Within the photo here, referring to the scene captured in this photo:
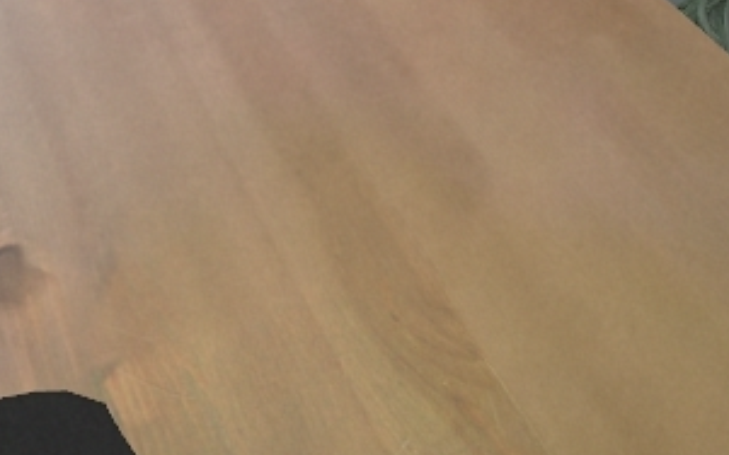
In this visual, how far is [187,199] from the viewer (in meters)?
0.300

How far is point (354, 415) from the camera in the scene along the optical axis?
238mm

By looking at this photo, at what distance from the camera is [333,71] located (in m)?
0.339

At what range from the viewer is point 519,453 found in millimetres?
226

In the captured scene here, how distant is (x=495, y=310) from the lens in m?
0.258

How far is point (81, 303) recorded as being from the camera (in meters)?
0.274

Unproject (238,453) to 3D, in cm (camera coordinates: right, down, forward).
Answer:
(-4.3, 7.9, 23.4)

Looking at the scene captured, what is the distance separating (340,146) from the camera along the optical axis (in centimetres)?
31.1

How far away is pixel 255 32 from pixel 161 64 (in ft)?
0.162

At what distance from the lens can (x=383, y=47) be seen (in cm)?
34.7

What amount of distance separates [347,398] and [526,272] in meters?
0.087

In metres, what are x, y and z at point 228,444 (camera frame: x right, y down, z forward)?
(-0.047, 0.076, 0.236)

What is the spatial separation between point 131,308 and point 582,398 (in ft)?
0.574

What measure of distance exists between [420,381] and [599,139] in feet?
0.464

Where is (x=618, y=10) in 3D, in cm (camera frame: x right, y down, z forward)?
(13.2, -11.1, 35.1)

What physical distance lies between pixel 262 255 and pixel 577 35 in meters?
0.194

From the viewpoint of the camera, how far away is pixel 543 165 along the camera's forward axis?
0.973ft
